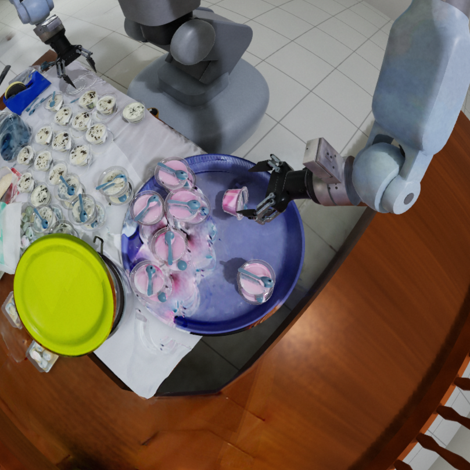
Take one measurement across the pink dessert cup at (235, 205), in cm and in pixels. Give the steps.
Real size ≈ 6.2 cm
Endpoints: (235, 189), (235, 216)
Size in the image = 216 - 189 = 27 px
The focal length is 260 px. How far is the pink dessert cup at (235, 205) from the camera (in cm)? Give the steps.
Depth = focal length × real size / size in the image = 260 × 6.2 / 27 = 59.7 cm
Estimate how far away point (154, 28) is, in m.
0.505
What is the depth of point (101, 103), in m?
0.654
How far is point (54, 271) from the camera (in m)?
0.443
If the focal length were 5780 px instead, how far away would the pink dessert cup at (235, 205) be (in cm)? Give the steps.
Depth = focal length × real size / size in the image = 5780 × 6.2 / 27 = 1327.3 cm
